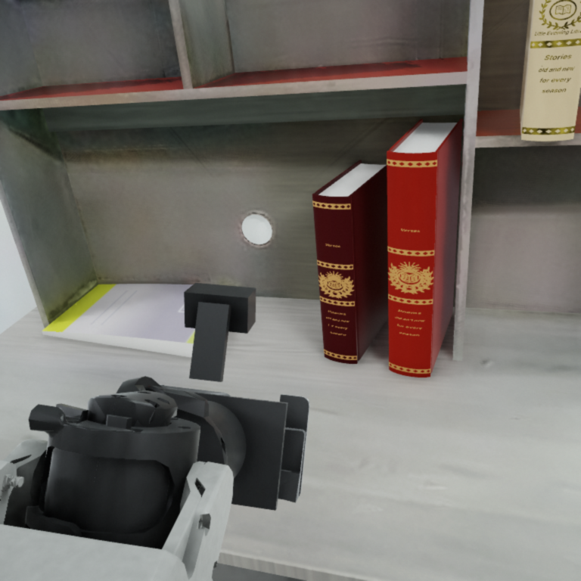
Tell me how far into the scene the bright red book at (x=417, y=233) sits, measured from the camera. (Unit: centimetres) Round it.
Answer:
59
Depth of pixel (x=439, y=277) from the viewer in centimetres? Round it.
Answer:
65
How far back is pixel (x=144, y=319) relative to pixel (x=97, y=520), as seen by the camera in centimetres? Round it.
Answer:
63
what is distance of pixel (x=263, y=438) to the camera
(Unit: centimetres) Round it.
Answer:
35
Find the depth of pixel (x=391, y=253). (Unit: centimetres) Round it.
Answer:
62
How far apart are the bright red book at (x=417, y=233) and pixel (x=430, y=163) in real space, point to point in centimetres? Round it.
Answer:
8
i need the depth for pixel (x=430, y=163)
(Unit: centimetres) Round it.
Answer:
56
